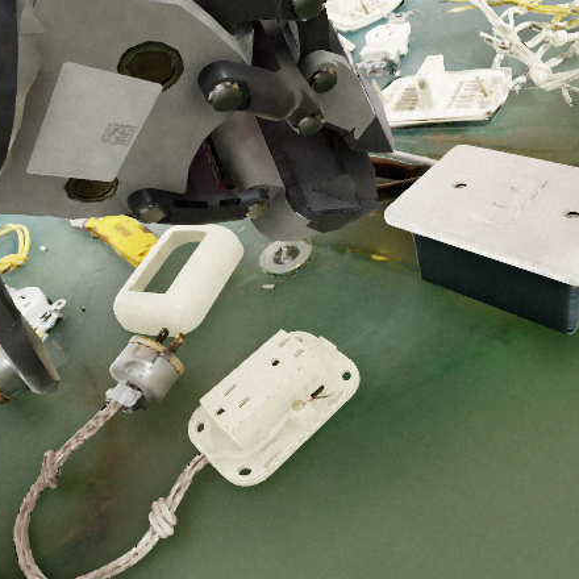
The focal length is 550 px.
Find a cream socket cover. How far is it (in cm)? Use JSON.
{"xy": [190, 296], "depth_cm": 35.4}
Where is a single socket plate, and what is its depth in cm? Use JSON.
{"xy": [465, 241], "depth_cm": 26.7}
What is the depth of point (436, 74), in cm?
43.4
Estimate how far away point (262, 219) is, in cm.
18.1
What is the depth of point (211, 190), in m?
0.159
